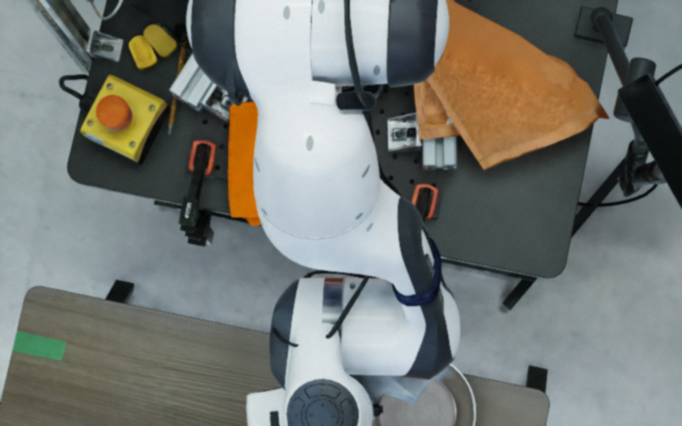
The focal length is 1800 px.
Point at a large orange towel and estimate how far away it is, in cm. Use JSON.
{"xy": [516, 85], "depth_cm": 206.3}
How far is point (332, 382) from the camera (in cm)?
170.3
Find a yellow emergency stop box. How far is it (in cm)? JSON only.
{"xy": [114, 110], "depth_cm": 204.3}
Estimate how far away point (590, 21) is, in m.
2.117
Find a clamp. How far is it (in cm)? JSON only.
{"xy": [202, 232], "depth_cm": 217.2}
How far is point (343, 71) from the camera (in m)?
1.475
